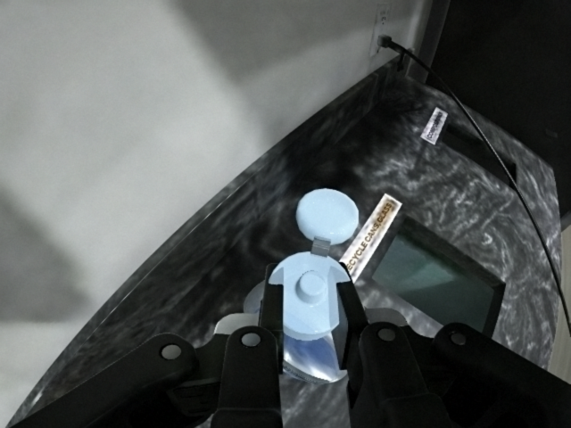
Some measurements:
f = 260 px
Input: Find the distance between the spot at 279,325 and the camera. In millimetres, please.
Output: 64 millimeters.
Input: Camera distance of the spot at 552,276? In millimetres, please.
Output: 317 millimeters.
Input: The spot at 395,243 is how far from the camera? In millimetres, please.
Output: 545 millimeters.
Input: For the spot at 428,102 and the spot at 444,197, which is farther from the camera?
Output: The spot at 428,102.
Input: Quick one: the spot at 468,125 or the spot at 348,334, which is farther out from the camera?
Output: The spot at 468,125.
Input: What's the straight distance from the spot at 468,125 over to the spot at 279,325? In millimetres, please.
Output: 776 millimeters.
Input: Please estimate how far the spot at 348,334 lies from the spot at 444,197. In millimetres, please.
Output: 462 millimeters.
